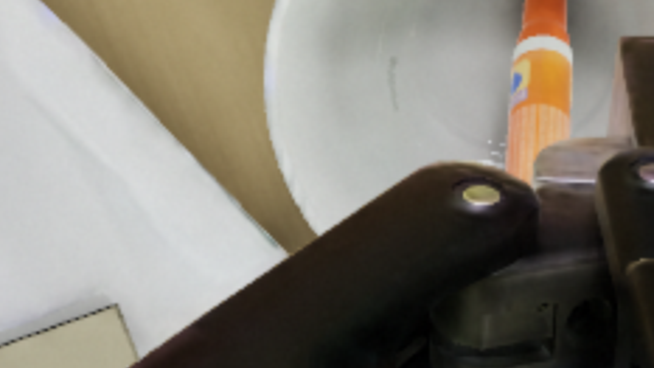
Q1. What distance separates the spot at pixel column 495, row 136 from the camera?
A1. approximately 366 millimetres

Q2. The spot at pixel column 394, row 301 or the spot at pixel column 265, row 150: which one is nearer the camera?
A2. the spot at pixel column 394, row 301

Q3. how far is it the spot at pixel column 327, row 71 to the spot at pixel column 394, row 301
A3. approximately 239 millimetres

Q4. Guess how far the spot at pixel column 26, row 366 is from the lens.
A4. approximately 361 millimetres

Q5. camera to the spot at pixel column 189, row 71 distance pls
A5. approximately 380 millimetres

